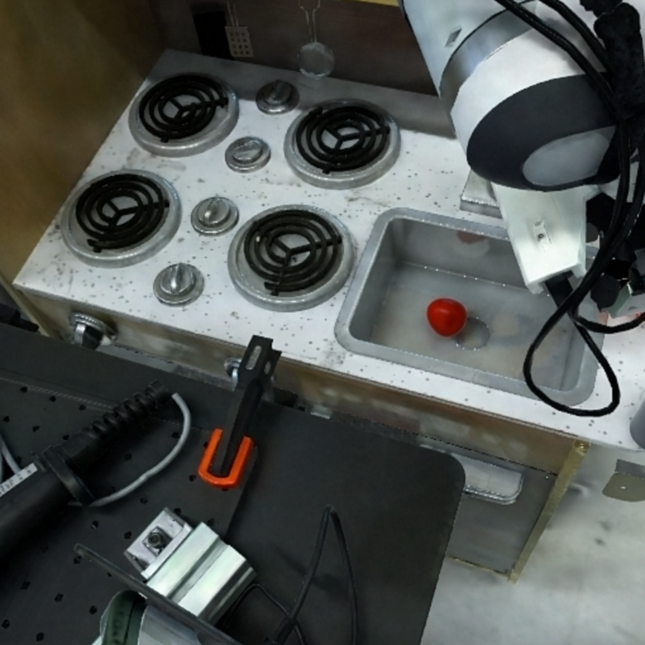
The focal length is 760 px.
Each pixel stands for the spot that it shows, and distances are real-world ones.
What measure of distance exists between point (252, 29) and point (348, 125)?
17.7cm

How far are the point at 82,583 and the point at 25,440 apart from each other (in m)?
0.118

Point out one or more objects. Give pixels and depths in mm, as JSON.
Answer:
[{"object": "oven knob", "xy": [86, 330], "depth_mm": 833}]

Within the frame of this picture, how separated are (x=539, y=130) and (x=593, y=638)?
950 millimetres

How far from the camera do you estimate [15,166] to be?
79.8cm

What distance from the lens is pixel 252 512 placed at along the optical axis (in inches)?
20.52

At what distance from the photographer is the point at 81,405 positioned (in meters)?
0.565

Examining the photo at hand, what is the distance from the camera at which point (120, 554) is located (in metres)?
0.504

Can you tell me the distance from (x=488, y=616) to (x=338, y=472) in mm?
725

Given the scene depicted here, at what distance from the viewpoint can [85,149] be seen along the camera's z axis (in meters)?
0.901

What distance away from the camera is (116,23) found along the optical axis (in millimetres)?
902

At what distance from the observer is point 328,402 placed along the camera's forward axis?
815 millimetres

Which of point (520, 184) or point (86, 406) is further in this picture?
point (86, 406)

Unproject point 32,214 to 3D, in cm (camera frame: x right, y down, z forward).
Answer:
(-31.4, -11.7, 83.9)

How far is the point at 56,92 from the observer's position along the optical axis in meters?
0.830

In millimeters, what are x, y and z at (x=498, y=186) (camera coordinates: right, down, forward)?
(121, -93, 524)

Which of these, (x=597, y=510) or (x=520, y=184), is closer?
(x=520, y=184)

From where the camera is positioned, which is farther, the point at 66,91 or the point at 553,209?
the point at 66,91
